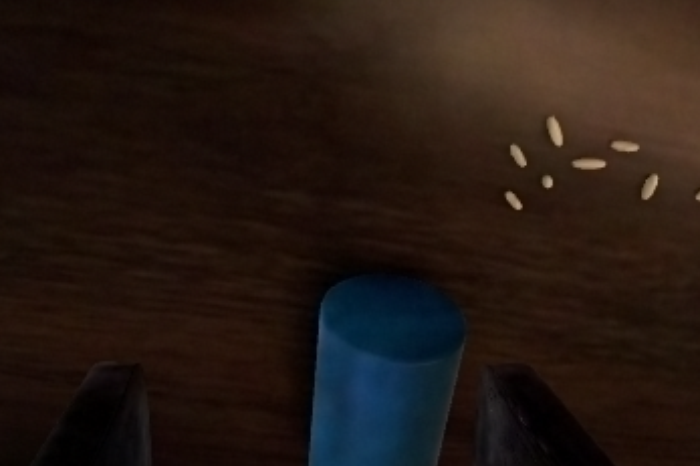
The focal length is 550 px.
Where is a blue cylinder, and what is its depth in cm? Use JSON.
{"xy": [396, 380], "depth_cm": 10.4}
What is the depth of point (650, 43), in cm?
10.6
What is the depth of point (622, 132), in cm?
11.4
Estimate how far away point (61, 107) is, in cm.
11.2
